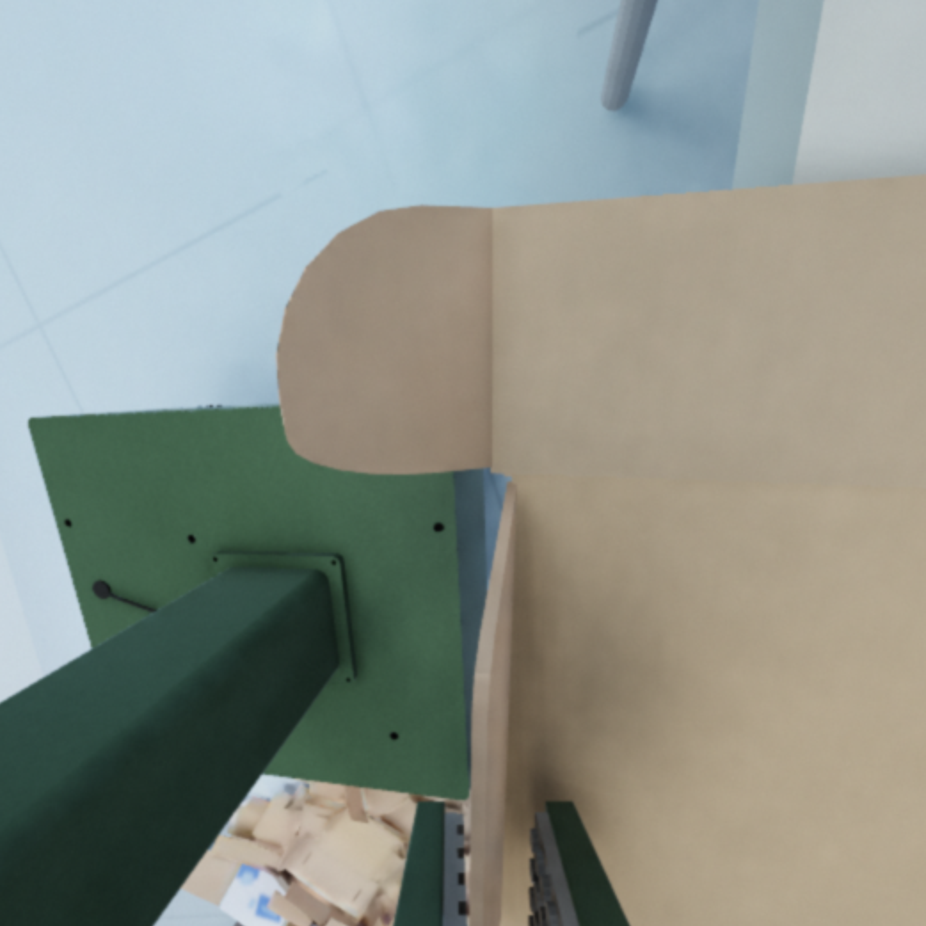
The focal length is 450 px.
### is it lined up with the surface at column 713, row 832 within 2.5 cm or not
No

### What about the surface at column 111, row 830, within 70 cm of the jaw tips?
Yes

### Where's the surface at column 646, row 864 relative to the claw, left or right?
Right

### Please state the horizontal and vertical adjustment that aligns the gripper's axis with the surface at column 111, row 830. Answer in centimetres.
Left: 21.4 cm, down: 15.2 cm

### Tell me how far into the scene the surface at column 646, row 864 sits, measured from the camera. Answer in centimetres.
8.6 cm

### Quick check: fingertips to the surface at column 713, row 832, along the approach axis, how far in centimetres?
0.8 cm

